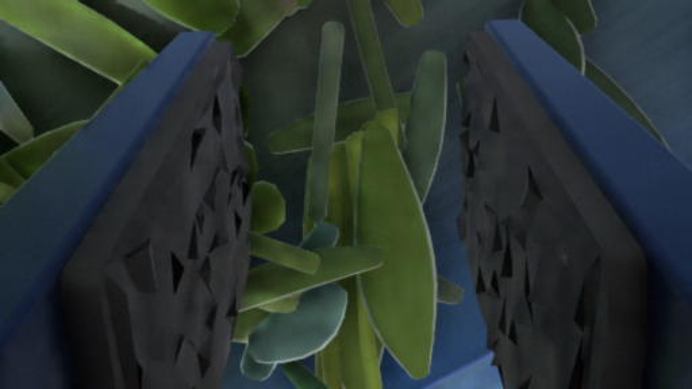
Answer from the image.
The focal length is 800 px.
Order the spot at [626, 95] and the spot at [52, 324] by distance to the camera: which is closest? spot at [52, 324]
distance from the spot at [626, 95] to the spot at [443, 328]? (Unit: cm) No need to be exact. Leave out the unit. 4
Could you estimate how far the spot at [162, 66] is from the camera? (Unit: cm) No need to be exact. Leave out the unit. 7
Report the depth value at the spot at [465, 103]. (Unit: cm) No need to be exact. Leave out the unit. 8
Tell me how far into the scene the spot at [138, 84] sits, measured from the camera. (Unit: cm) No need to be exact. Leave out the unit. 7
